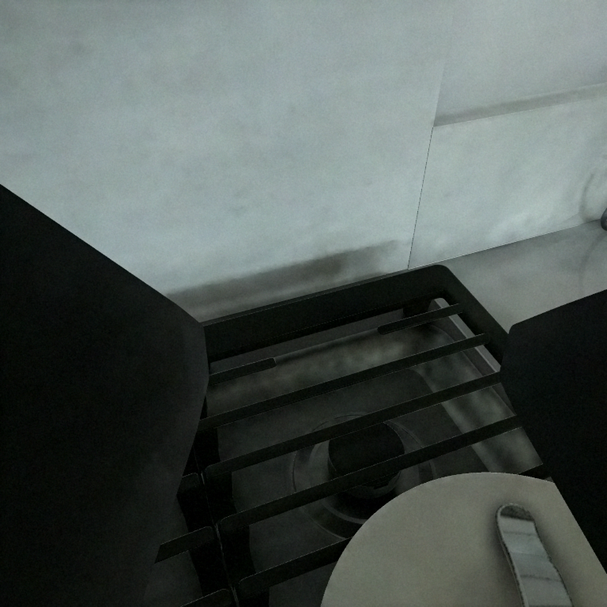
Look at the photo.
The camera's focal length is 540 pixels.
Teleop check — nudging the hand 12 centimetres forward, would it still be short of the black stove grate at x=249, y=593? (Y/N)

N.

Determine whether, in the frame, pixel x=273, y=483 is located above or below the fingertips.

Below.

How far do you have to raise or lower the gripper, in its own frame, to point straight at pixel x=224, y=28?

3.1 centimetres up.

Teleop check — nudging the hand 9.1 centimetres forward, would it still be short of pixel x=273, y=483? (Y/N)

Y.

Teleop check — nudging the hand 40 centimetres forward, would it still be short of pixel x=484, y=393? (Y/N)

N.

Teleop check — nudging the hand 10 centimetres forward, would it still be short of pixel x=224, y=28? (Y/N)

Y.

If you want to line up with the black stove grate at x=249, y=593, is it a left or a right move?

Left.

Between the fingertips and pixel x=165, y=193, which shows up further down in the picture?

The fingertips.

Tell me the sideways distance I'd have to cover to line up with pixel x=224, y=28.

5.8 centimetres left.

